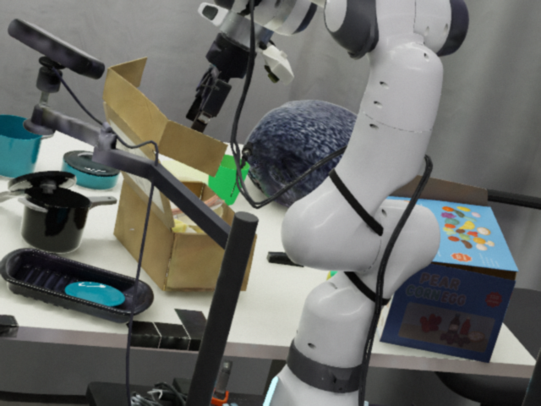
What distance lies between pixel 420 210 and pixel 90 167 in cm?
97.4

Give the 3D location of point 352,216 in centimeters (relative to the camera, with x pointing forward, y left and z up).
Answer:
(306.1, -11.9, -1.9)

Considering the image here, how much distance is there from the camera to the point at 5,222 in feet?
12.189

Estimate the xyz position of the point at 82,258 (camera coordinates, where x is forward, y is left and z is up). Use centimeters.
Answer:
(365.5, 32.4, -9.5)

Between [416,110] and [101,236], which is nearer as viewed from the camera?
[416,110]

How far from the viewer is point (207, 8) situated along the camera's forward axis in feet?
11.655

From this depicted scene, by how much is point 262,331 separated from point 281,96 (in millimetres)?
1184

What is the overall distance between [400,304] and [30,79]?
119.2 centimetres

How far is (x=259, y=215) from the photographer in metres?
4.045

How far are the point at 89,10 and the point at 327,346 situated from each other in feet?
4.873

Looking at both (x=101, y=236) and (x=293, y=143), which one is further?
(x=293, y=143)

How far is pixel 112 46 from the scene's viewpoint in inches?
176.00

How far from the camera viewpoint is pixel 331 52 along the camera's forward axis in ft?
15.243

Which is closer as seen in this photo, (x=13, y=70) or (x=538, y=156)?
(x=13, y=70)

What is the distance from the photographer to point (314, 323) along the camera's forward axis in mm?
3155

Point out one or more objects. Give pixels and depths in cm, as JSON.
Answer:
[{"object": "black pot lid", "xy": [55, 178], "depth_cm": 366.6}, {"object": "brown cardboard box", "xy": [193, 147], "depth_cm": 346.1}]

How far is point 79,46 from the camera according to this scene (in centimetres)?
445.2

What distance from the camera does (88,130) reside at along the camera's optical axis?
10.357 ft
